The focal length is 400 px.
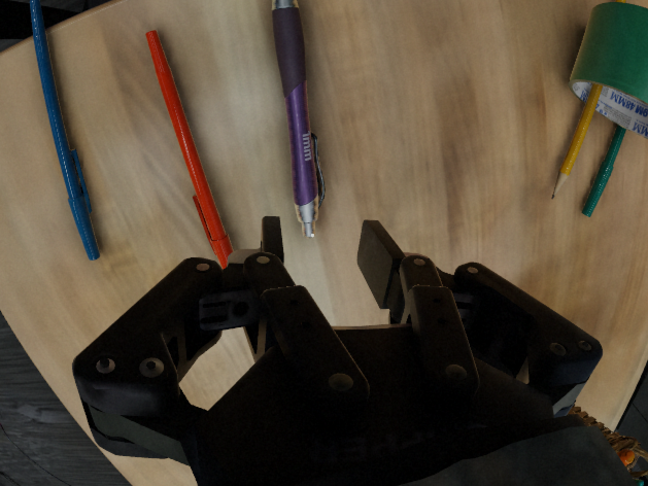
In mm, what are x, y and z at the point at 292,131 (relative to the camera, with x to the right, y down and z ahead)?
(-15, -53, 187)

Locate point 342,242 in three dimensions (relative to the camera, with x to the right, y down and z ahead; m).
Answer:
(0.011, 0.000, 0.231)

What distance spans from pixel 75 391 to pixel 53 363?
0.032 m

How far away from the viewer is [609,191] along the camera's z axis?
0.813ft

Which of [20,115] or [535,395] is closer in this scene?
[535,395]

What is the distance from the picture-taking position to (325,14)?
17.4 centimetres

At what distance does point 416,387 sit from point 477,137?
172 mm

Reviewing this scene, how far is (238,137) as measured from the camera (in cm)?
19.5

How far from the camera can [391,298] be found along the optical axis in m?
0.142

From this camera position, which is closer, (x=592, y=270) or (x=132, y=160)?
(x=132, y=160)

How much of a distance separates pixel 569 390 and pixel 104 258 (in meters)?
0.234

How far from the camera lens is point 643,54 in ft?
0.452

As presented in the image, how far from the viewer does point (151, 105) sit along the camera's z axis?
0.592 feet

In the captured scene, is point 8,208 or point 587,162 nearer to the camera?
point 8,208

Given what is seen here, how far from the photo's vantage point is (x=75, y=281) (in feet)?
0.718

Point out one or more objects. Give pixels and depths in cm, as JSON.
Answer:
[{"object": "yellow pencil", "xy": [575, 150], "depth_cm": 21.6}, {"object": "blue writing utensil", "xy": [45, 76], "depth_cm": 15.6}, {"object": "red-orange pen", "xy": [180, 133], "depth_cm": 18.1}, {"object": "green tape", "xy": [633, 43], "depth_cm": 14.1}, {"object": "purple pen", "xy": [291, 58], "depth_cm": 16.8}]

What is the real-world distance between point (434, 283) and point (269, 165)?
117 millimetres

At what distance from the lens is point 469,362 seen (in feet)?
0.272
